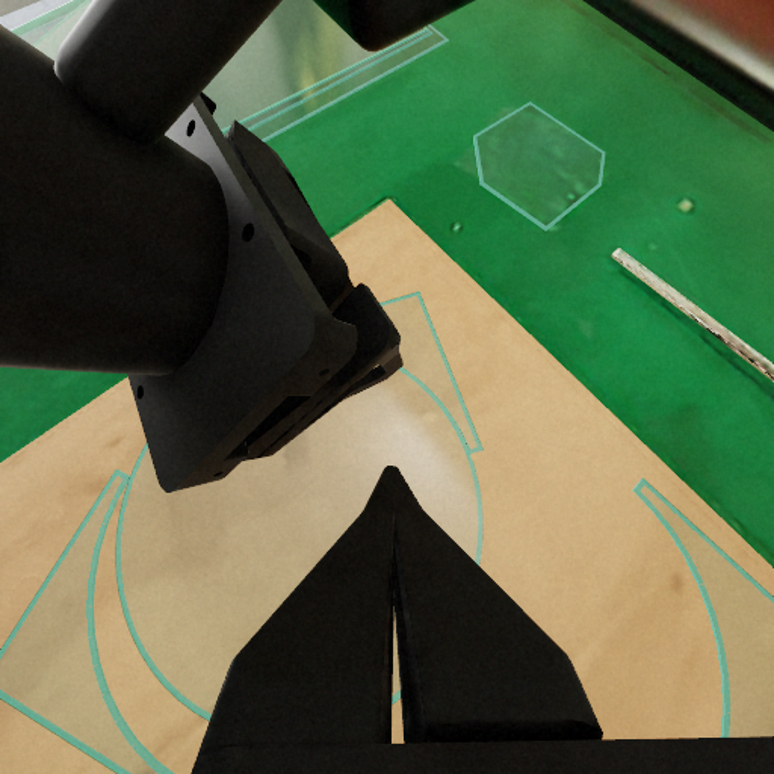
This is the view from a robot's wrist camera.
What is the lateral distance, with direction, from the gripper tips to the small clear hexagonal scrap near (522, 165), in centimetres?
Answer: Should be 9.7cm right.
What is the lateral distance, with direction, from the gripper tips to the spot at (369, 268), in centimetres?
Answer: Should be 1.2cm left.
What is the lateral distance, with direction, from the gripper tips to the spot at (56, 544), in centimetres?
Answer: Should be 16.6cm left.
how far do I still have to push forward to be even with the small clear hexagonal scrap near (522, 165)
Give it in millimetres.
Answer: Roughly 174mm ahead of the tips.
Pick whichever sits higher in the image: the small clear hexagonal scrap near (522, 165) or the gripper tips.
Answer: In the image, the small clear hexagonal scrap near (522, 165) appears higher than the gripper tips.
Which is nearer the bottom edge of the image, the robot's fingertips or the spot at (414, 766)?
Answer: The spot at (414, 766) is nearer the bottom of the image than the robot's fingertips.
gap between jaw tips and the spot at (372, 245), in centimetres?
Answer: It measures 15.0cm.
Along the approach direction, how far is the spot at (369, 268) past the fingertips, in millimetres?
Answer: Approx. 116mm.
